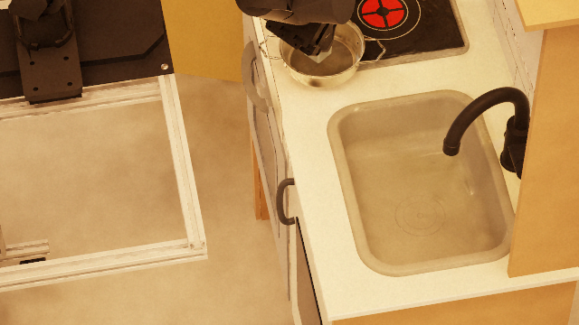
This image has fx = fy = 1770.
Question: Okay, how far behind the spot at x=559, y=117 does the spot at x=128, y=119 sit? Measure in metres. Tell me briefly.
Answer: The spot at x=128, y=119 is 1.23 metres farther back.

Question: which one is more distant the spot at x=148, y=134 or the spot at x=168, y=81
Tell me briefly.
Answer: The spot at x=148, y=134 sits farther back.

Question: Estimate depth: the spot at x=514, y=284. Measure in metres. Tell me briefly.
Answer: I'd say 1.92 metres.

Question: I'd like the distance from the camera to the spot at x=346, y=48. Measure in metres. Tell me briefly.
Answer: The spot at x=346, y=48 sits about 2.12 metres away.

